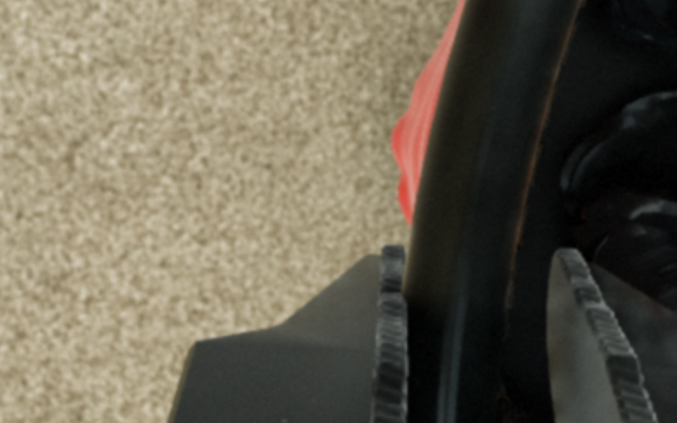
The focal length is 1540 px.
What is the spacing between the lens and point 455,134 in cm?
10.7

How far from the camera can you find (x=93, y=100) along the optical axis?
396 mm

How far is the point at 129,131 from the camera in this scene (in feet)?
1.303

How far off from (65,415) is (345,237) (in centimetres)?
8.8

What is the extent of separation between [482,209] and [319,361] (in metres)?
0.018

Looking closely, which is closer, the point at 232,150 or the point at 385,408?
the point at 385,408

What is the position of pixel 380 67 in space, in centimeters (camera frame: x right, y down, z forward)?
(1.1, -3.7, 39.9)

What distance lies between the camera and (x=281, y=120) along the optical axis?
1.308 ft

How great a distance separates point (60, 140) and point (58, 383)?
65 millimetres

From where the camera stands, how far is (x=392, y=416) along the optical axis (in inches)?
3.49

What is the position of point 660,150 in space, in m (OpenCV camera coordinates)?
(0.078, -0.015, 0.376)

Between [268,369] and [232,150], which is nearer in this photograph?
[268,369]

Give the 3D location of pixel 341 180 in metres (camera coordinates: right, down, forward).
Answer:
(0.001, -0.008, 0.401)

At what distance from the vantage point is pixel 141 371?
1.326 ft

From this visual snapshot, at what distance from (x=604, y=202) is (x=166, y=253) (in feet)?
0.383

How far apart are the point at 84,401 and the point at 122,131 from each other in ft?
0.238

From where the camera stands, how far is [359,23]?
0.397 metres

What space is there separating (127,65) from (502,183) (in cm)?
29.8

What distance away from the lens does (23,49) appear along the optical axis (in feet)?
1.291

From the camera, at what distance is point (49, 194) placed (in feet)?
1.305
